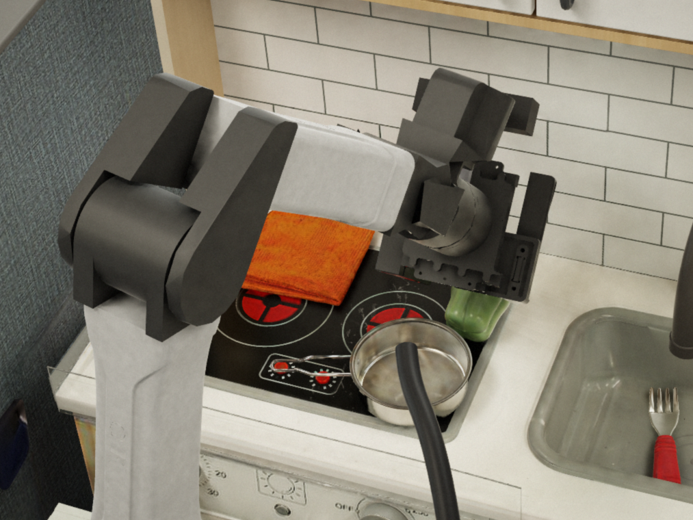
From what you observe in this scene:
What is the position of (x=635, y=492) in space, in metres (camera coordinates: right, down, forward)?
(0.218, 0.176, 1.291)

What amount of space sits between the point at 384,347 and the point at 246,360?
11.5cm

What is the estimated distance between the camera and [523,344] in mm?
1411

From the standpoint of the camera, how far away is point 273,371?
1402 millimetres

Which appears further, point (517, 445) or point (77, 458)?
point (77, 458)

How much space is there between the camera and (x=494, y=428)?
1347mm

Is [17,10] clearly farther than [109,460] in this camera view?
Yes

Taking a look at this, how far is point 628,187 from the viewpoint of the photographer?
1.40 metres

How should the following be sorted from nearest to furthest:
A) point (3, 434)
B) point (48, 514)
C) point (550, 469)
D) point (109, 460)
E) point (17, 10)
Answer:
point (109, 460), point (550, 469), point (17, 10), point (3, 434), point (48, 514)

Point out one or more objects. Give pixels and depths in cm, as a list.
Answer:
- fork [666,472]: 136.6 cm

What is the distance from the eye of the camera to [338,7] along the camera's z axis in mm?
1388

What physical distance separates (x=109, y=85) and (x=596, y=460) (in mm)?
555

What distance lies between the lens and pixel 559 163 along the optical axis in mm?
1413

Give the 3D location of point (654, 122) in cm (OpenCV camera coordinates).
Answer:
(24.2, -10.9, 134.8)

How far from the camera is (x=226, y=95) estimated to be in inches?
59.10

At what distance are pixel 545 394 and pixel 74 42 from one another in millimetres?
508

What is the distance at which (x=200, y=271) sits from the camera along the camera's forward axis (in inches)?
36.50

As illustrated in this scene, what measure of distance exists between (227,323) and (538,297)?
0.865 feet
